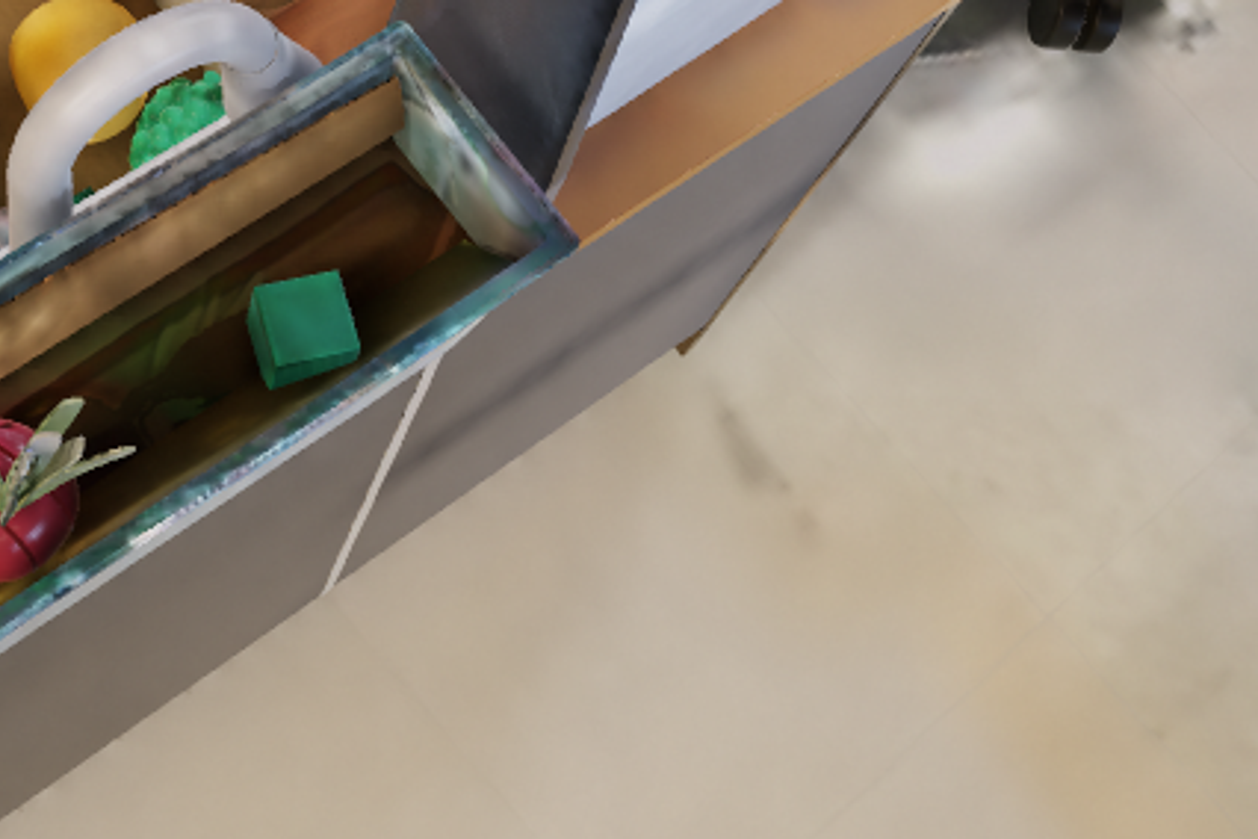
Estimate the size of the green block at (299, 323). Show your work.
Actual size ≈ 3.2 cm
Endpoints: (287, 281), (315, 374)
Size in pixels = √((315 − 287)² + (374 − 281)²) = 97 px
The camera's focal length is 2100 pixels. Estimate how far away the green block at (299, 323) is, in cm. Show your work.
Depth = focal length × actual size / size in pixels = 2100 × 3.2 / 97 = 69.3 cm
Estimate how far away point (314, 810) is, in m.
1.38
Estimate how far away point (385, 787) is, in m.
1.40
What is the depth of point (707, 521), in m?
1.50
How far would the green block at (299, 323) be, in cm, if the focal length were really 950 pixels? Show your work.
Depth = focal length × actual size / size in pixels = 950 × 3.2 / 97 = 31.3 cm
